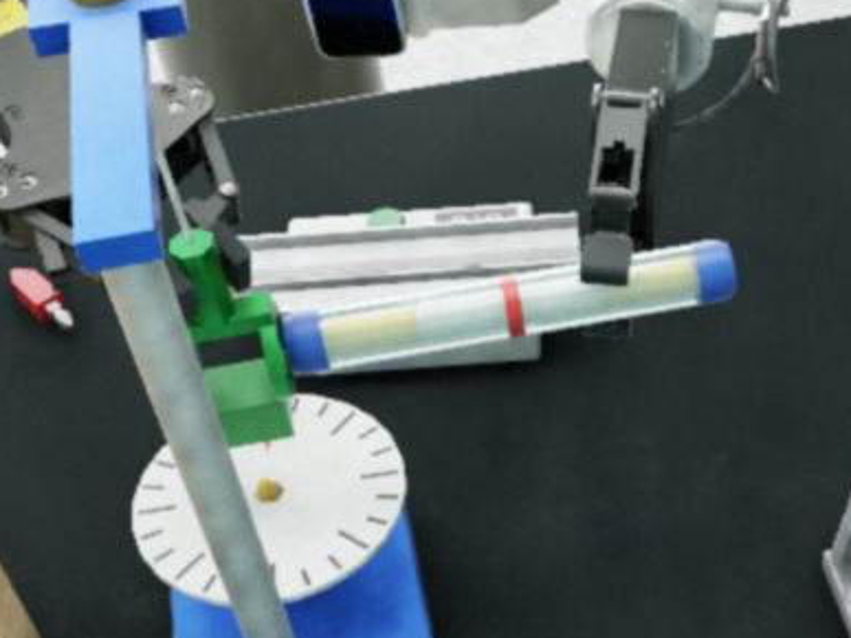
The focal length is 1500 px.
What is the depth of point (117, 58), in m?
0.422
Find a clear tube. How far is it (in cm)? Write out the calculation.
Position in the image: (662, 276)
Endpoints: (285, 345), (733, 268)
Size in the image = sqrt((733 - 285)^2 + (345 - 268)^2) = 455 px
Physical size ≈ 17.1 cm
Distance = focal length * physical size / size in the image = 1500 * 17.1 / 455 = 56.4 cm
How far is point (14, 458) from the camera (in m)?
0.739
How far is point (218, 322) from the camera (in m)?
0.540
